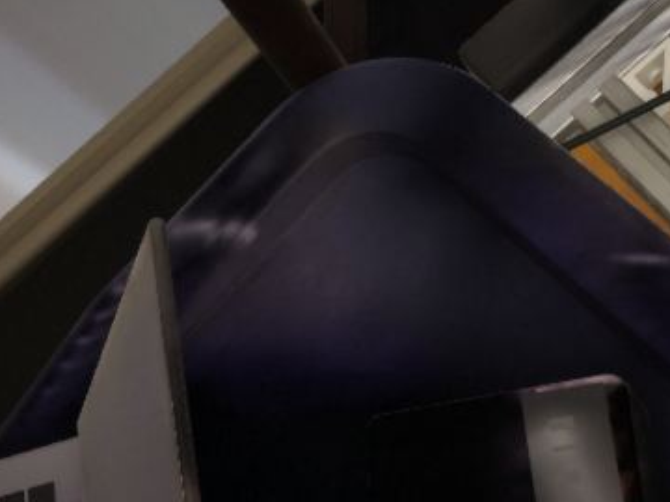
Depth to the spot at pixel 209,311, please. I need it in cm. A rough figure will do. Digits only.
75
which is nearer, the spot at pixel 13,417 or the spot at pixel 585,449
spot at pixel 585,449
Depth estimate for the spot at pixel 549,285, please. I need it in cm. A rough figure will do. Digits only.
68
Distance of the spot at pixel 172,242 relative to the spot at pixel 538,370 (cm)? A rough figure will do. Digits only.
20
